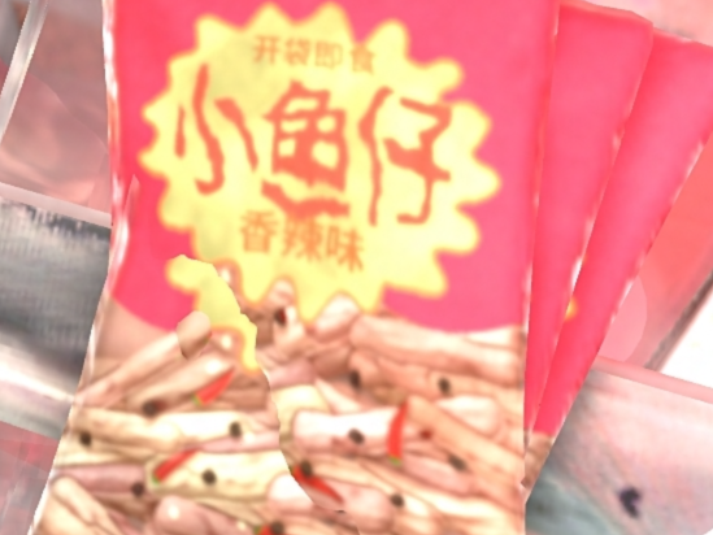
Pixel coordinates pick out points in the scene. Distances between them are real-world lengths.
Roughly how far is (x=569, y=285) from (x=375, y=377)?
33 mm

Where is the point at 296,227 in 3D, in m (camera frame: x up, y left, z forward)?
(0.006, 0.009, 0.232)

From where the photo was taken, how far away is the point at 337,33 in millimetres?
227

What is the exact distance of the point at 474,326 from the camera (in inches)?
8.86

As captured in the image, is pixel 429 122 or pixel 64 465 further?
pixel 64 465

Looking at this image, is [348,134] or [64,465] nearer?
[348,134]

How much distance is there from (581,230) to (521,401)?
0.03 metres

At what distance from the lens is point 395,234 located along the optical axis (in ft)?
0.74

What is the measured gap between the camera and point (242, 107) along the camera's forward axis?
0.23 metres

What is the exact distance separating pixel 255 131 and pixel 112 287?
0.124 feet

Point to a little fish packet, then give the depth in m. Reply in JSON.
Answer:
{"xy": [404, 81], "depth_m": 0.226}

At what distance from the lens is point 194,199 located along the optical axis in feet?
0.78

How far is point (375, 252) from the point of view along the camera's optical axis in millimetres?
226

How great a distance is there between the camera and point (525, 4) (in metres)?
0.22

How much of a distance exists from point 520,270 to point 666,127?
1.34 inches

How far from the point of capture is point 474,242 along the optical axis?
0.739 ft

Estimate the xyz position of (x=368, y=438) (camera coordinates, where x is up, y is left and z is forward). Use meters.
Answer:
(-0.027, -0.002, 0.231)
